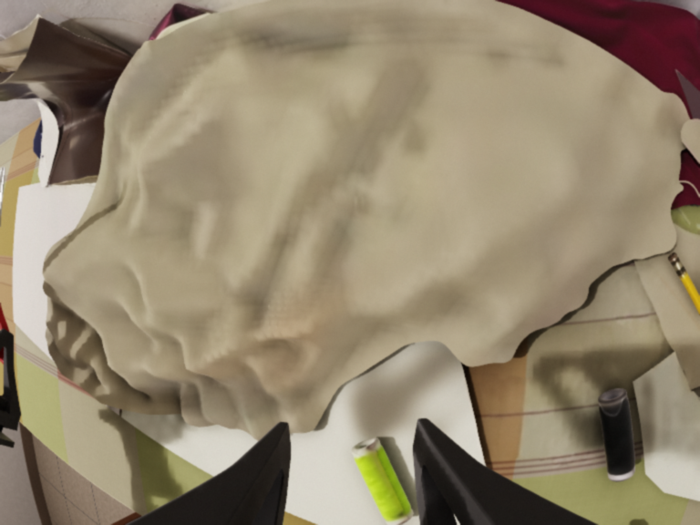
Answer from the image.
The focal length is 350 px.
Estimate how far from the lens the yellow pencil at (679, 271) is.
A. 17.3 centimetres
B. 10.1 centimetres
A.
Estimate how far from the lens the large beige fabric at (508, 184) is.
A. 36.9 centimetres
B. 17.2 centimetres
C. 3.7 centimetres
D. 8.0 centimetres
B.
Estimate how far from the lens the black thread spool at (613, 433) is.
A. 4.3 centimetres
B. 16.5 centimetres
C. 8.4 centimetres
B.
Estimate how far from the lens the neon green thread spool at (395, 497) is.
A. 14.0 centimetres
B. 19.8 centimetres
B.
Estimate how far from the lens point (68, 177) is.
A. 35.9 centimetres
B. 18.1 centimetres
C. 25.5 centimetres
A.
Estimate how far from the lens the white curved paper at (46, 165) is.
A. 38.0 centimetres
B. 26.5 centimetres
A.
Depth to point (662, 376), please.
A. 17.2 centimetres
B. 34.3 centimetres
A.
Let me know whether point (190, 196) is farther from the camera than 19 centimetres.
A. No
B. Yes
B.
